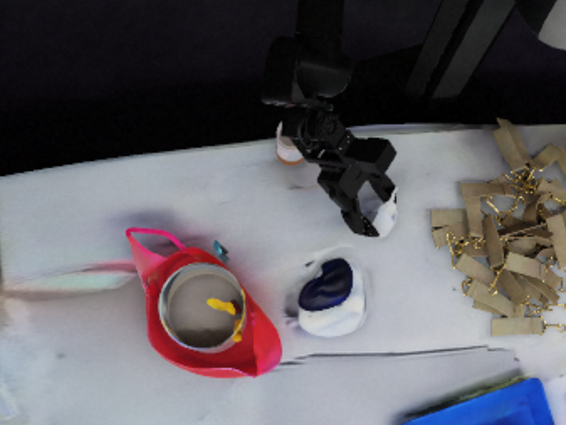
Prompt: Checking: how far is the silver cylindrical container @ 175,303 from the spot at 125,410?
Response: 8.6in

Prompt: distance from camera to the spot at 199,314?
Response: 37.8in

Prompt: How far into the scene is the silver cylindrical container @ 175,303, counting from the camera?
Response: 38.0in

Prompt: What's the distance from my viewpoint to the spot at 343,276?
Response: 39.6in

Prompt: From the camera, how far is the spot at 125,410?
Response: 37.3in

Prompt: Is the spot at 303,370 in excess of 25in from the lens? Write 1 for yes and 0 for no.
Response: 1

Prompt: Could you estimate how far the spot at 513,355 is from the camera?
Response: 38.8in

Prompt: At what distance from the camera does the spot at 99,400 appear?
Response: 37.5in

